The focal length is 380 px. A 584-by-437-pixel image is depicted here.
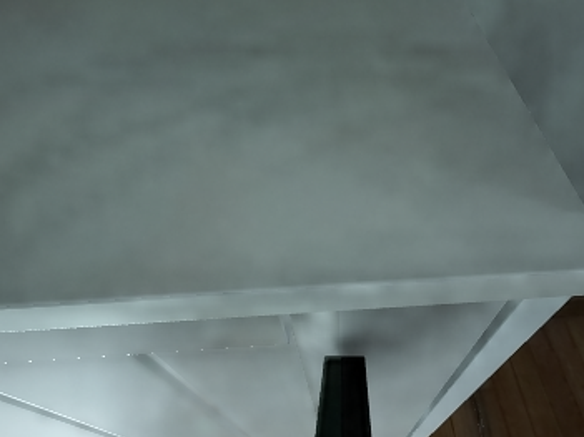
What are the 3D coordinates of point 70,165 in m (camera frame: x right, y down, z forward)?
(-0.039, -0.009, 0.076)

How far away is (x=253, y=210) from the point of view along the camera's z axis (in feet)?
0.21

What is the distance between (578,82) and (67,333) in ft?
0.38

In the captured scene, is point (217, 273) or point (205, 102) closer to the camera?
point (217, 273)

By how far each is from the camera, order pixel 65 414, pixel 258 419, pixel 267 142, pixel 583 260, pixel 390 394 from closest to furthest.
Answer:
1. pixel 583 260
2. pixel 267 142
3. pixel 390 394
4. pixel 65 414
5. pixel 258 419

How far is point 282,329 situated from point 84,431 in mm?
181

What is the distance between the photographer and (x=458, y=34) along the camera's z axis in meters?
0.10

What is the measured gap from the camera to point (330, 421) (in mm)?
78

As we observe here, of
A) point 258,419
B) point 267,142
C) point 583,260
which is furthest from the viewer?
point 258,419

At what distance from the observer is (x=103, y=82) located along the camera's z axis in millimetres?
94

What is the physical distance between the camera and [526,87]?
0.07 metres

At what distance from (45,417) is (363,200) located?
20.0 centimetres

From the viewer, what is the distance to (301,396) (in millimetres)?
172

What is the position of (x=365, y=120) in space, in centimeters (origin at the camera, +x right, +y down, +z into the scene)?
(1.6, -2.0, 7.6)

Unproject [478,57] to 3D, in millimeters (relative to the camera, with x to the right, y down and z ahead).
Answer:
(46, -39, 88)

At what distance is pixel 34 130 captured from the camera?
0.08 m

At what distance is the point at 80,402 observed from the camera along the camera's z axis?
0.559 feet

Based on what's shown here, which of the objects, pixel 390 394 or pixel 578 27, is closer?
pixel 578 27

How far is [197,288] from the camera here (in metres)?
0.06

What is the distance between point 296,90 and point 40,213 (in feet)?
0.17

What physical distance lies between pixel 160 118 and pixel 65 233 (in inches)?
1.18

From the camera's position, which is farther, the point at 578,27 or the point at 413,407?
the point at 413,407

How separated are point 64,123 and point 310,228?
0.06 m
